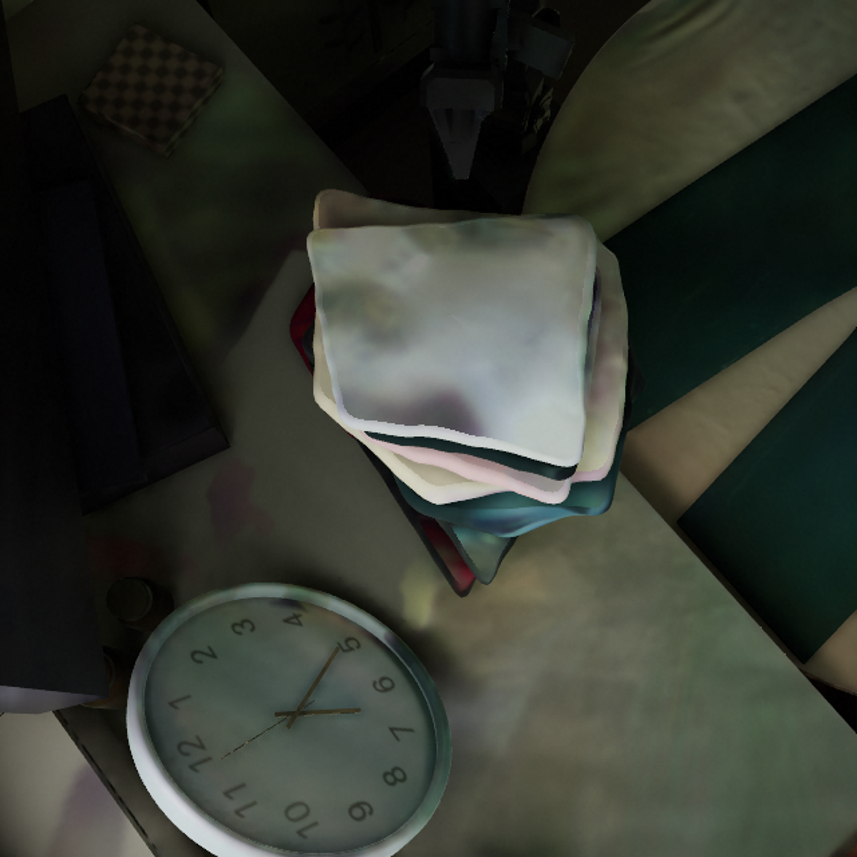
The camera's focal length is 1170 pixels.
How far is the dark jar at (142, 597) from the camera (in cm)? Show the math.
Real size ≈ 5.1 cm
Edges: (128, 626), (151, 580)
Size in pixels = √((151 - 128)² + (626 - 580)²) = 51 px
Depth = focal length × real size / size in pixels = 1170 × 5.1 / 51 = 117.0 cm
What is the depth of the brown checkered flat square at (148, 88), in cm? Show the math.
Real size ≈ 12.7 cm
Edges: (107, 59), (195, 121)
Size in pixels = √((195 - 107)² + (121 - 59)²) = 108 px
Depth = focal length × real size / size in pixels = 1170 × 12.7 / 108 = 137.6 cm
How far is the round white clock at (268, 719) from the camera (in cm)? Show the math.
Real size ≈ 31.1 cm
Edges: (127, 719), (448, 719)
Size in pixels = 448 - 127 = 321 px
Depth = focal length × real size / size in pixels = 1170 × 31.1 / 321 = 113.4 cm
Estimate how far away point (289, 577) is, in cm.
124.7
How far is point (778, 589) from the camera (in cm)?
126.4
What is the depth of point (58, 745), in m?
1.092
